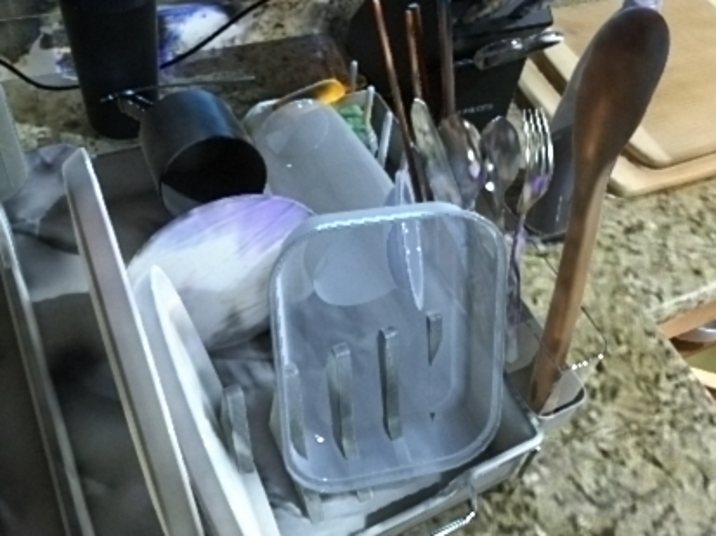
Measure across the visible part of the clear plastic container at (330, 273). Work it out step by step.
Physical size ≈ 15.8 cm
Opposite edges: (274, 357), (504, 335)
Size in the image = sqrt((504 - 274)^2 + (357 - 335)^2) = 231 px
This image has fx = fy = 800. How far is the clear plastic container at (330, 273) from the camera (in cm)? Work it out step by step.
Distance from the camera = focal length * physical size / size in the image = 800 * 15.8 / 231 = 54.7 cm
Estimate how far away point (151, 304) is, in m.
0.402
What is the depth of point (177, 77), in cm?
88.6
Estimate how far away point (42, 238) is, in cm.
68.6
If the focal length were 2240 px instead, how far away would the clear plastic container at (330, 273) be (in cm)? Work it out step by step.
Distance from the camera = focal length * physical size / size in the image = 2240 * 15.8 / 231 = 153.2 cm
